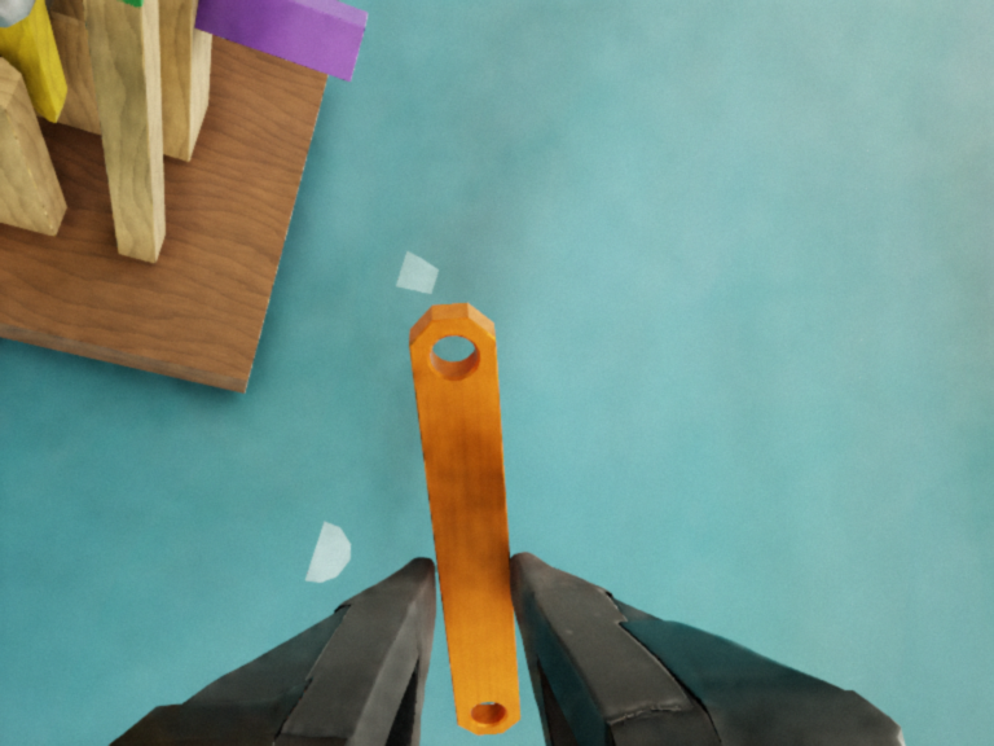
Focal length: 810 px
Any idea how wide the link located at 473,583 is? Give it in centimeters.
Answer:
~1.4 centimetres
